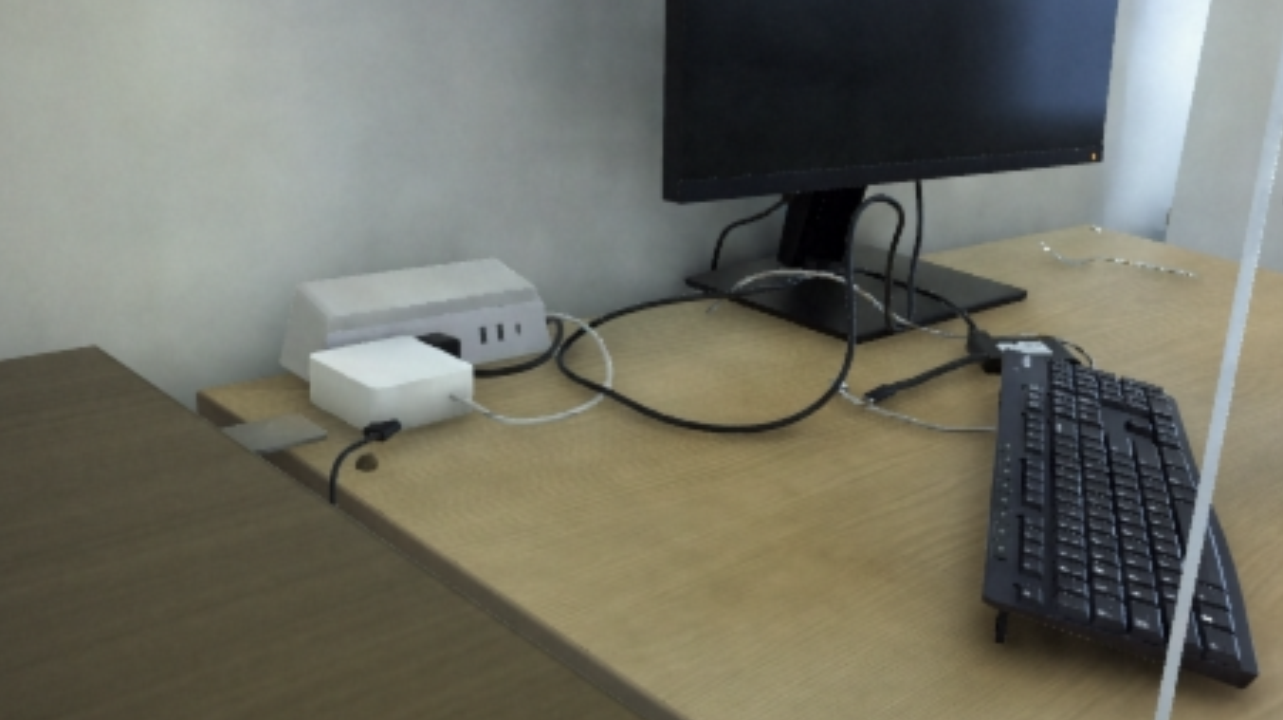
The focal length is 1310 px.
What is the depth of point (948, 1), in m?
1.179
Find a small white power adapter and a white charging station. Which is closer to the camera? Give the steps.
Small white power adapter: at (385, 391), depth ≈ 84.6 cm
White charging station: at (485, 325), depth ≈ 100.0 cm
Depths: 84.6 < 100.0
Closer to the camera: small white power adapter
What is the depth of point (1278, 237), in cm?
176.9
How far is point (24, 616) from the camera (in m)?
0.539
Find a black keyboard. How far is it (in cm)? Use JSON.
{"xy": [1051, 536], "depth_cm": 74.5}
